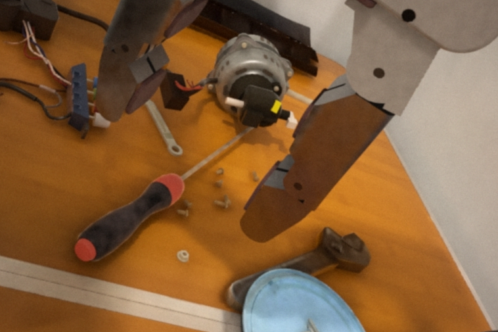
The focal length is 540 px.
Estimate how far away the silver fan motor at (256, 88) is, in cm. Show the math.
True span ≈ 9.2 cm
Edges: (231, 114), (286, 59)
Apparent span = √((286 − 231)² + (114 − 59)²) = 78 px
Distance from the camera = focal length × true span ÷ apparent span = 540 × 9.2 ÷ 78 = 63.7 cm
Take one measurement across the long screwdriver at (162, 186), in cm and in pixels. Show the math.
True span ≈ 2.5 cm
Edges: (156, 178), (173, 203)
Apparent span = √((173 − 156)² + (203 − 178)²) = 30 px
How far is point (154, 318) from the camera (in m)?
0.382
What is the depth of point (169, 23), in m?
0.278
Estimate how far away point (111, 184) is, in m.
0.462
